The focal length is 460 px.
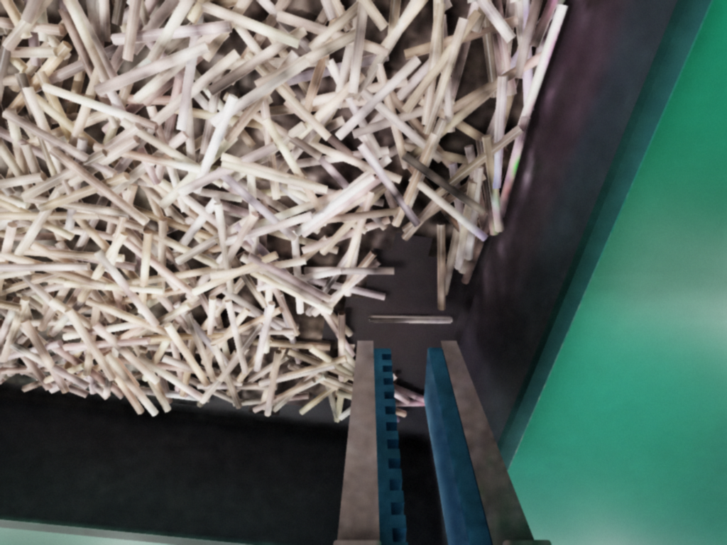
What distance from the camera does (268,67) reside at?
10.3cm

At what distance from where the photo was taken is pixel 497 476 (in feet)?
0.23

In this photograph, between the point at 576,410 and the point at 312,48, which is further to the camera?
the point at 576,410

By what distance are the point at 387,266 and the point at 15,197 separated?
0.312 feet

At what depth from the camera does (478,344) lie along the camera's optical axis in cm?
12.6

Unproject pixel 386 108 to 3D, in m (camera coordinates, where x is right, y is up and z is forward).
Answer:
(0.005, 0.038, 0.107)

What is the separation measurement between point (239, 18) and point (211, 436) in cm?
12.2

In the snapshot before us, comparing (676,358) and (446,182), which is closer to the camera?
(446,182)

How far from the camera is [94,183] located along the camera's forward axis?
10.6cm

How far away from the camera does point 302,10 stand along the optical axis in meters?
0.10

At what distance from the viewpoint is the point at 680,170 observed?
12.1cm

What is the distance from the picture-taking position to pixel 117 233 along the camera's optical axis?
0.12 meters

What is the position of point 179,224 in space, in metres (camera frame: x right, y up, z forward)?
(-0.048, 0.012, 0.120)

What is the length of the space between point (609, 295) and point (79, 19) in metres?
0.15

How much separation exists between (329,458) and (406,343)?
0.05 m

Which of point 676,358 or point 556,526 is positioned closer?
point 676,358

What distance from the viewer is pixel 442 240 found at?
124 mm

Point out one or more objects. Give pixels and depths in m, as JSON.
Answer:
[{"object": "stray pin", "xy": [402, 318], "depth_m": 0.136}]
